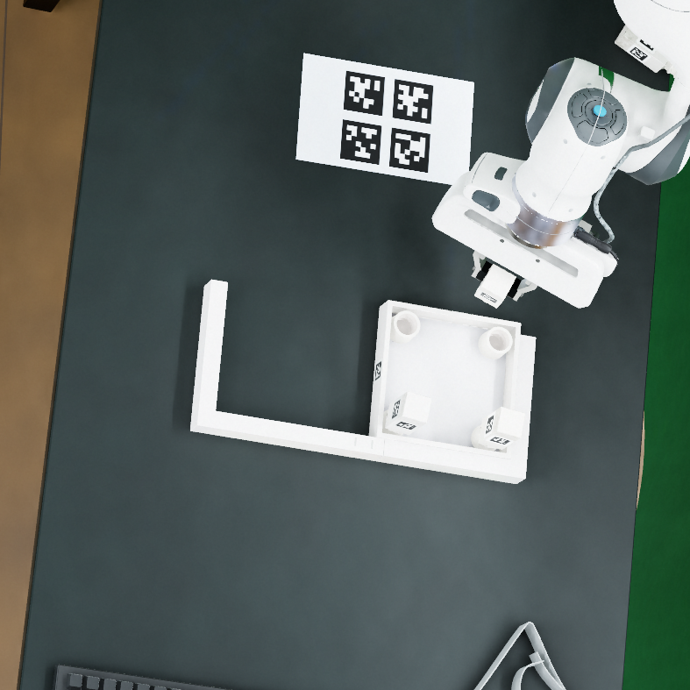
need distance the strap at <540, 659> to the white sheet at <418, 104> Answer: Roughly 0.67 meters
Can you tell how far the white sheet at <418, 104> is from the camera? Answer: Roughly 4.57 meters
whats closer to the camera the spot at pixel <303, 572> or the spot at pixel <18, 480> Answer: The spot at pixel <303, 572>
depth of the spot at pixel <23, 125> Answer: Roughly 5.20 meters
